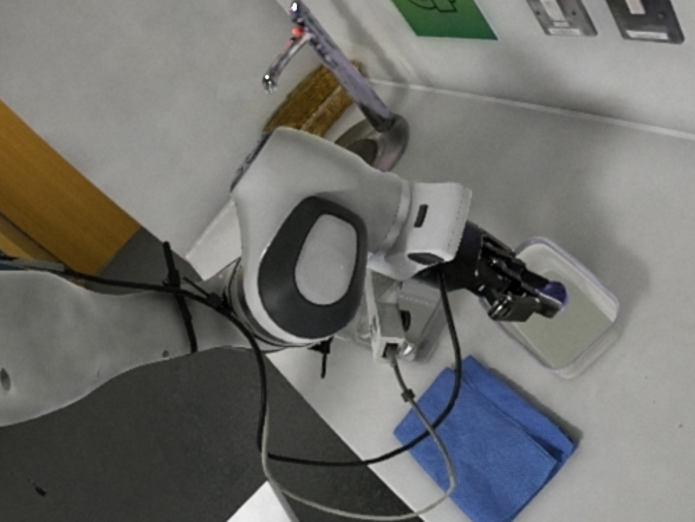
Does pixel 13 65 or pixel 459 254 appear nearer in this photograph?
pixel 459 254

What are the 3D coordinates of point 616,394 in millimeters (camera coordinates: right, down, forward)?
(274, 147, 550)

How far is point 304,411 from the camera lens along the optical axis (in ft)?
6.884

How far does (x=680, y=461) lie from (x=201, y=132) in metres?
1.107

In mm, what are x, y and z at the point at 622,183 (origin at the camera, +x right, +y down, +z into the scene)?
(354, -91, 685)

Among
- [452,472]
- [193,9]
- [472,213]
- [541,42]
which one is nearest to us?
[452,472]

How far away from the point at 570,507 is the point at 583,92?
547mm

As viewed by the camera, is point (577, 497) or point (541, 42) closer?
point (577, 497)

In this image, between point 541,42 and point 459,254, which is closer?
point 459,254

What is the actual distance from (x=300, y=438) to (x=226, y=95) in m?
1.287

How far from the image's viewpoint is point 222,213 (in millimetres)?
1326

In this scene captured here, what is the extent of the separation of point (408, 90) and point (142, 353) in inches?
33.10

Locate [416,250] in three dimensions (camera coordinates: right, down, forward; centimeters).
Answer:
(5.6, -0.8, 47.2)

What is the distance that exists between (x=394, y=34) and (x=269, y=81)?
0.248 meters

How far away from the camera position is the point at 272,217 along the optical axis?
0.449 m

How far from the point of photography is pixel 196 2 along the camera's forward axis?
44.25 inches

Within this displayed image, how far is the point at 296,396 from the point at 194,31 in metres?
1.436

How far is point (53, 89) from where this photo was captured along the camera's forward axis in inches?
40.94

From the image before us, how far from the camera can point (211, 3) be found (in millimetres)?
1142

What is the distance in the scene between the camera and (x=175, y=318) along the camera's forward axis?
1.637ft

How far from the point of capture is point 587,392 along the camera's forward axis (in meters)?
0.573

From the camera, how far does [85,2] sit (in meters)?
1.007

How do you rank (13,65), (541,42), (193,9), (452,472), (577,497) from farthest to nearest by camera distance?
(193,9), (13,65), (541,42), (577,497), (452,472)
